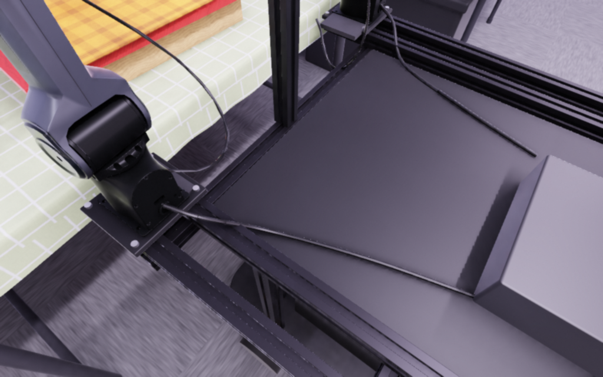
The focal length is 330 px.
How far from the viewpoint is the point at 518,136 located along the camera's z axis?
1.926 feet

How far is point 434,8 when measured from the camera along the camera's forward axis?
4.181ft

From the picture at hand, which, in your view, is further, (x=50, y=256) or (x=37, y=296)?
(x=50, y=256)

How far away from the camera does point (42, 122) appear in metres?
0.29

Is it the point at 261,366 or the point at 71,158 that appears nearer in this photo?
the point at 71,158

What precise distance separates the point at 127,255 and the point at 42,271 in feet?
0.91

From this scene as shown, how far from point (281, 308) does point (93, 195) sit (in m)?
0.40

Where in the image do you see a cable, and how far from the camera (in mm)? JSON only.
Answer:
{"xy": [216, 221], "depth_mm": 428}

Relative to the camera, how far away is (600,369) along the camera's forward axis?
0.36m

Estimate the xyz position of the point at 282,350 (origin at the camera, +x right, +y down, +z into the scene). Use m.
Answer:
(-0.020, 0.178, 0.367)

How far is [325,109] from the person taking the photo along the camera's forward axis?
0.61 metres

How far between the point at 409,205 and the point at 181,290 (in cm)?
90.3

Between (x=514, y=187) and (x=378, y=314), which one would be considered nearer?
(x=378, y=314)

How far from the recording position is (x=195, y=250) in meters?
1.21

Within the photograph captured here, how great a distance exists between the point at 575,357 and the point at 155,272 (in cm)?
113.6

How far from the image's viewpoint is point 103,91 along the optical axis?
32.2 centimetres

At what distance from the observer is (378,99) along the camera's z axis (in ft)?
2.08

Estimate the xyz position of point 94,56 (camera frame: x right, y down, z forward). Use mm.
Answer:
(-303, -193, 489)
